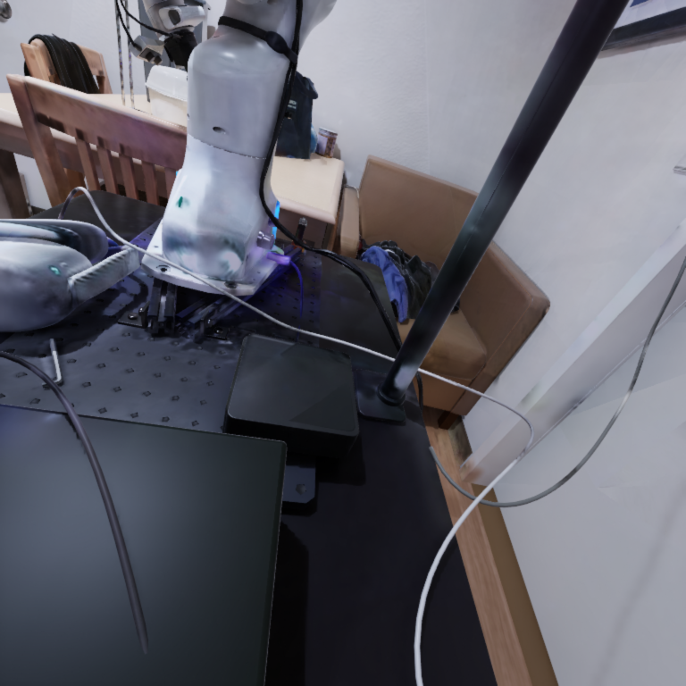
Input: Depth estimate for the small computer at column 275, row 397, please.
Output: 29.9 cm
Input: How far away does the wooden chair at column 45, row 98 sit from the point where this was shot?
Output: 62.8 cm
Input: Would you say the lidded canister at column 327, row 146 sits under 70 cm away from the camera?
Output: No
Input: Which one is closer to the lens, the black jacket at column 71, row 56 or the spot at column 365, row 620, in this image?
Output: The spot at column 365, row 620
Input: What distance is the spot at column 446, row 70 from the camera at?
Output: 136.1 cm
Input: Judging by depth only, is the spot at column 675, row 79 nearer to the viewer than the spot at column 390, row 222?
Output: Yes
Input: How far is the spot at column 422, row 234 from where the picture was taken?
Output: 149.2 cm
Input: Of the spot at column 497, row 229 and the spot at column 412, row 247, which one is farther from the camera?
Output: The spot at column 412, row 247
